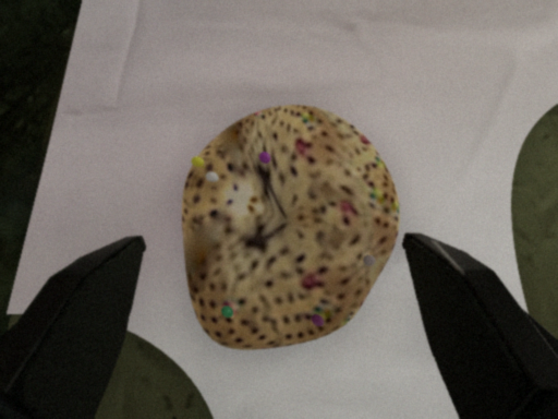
**The beige dotted pincushion seen at (251, 231) is how far from the point at (402, 392)?**
roughly 7.9 centimeters

**How far away from the viewer does the beige dotted pincushion seen at (251, 231) sit?**
roughly 10.6 centimeters

**When you look at this photo, can you tell me which of the two, the point at (425, 295) or the point at (474, 71), is positioned farther away from the camera that took it?**
the point at (474, 71)

**From the camera's point of view, is the point at (223, 97) or the point at (129, 369) farther away?**
the point at (223, 97)

**Which of the point at (402, 392) and the point at (241, 80) is the camera farther from?**
the point at (241, 80)

**Where along the depth axis is the point at (264, 156), counting from the camera?**
roughly 10.2 centimeters

**Find the distance between the point at (264, 156) and the point at (223, 97).**
roughly 6.2 centimeters

